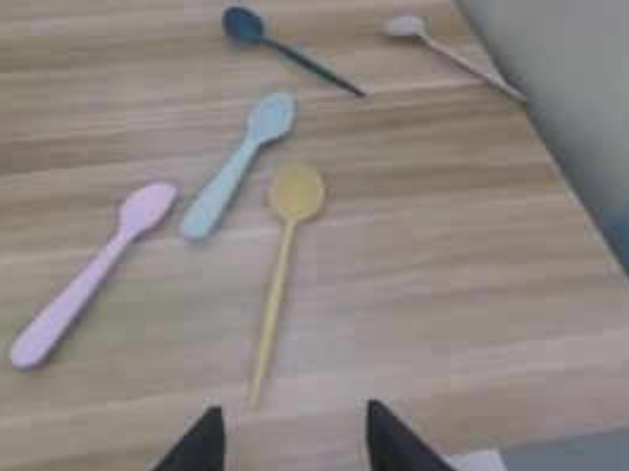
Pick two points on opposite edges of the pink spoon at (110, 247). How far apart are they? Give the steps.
Actual span ≈ 15.1 cm
Endpoints: (14, 363), (165, 183)
Apparent span = √((165 − 14)² + (363 − 183)²) = 235 px
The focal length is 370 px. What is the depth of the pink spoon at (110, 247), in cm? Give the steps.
Distance from the camera = focal length × actual span / apparent span = 370 × 15.1 / 235 = 23.8 cm
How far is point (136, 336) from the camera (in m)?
0.23
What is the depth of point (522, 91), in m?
0.34
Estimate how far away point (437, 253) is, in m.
0.26
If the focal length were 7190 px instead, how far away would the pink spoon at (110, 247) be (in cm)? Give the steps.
Distance from the camera = focal length × actual span / apparent span = 7190 × 15.1 / 235 = 462.0 cm
